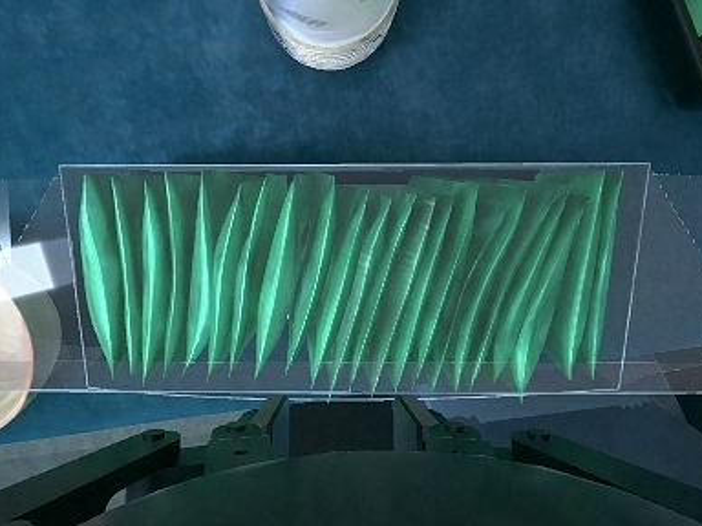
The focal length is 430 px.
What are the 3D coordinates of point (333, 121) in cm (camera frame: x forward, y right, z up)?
(25.7, -1.1, 8.5)

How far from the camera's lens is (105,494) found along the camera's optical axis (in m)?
0.078

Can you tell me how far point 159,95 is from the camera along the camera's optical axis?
0.818 feet

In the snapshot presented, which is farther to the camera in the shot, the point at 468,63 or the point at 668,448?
the point at 668,448

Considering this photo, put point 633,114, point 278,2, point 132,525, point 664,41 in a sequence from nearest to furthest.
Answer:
point 132,525
point 278,2
point 664,41
point 633,114

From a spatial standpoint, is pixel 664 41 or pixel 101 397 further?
pixel 101 397

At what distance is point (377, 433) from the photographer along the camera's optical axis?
0.379m

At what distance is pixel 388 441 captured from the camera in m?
0.368

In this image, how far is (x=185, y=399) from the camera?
0.289 metres

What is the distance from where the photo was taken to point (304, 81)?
25.1 centimetres

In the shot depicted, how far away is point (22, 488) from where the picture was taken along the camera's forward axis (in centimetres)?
7.2

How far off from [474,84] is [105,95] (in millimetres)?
219

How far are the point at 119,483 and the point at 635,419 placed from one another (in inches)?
18.21

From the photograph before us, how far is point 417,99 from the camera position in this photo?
25.6 cm

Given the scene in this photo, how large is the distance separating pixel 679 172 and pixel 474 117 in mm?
132

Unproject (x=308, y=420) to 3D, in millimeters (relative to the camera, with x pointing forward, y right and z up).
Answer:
(401, -41, -149)

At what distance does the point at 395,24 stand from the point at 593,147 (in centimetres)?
14.0
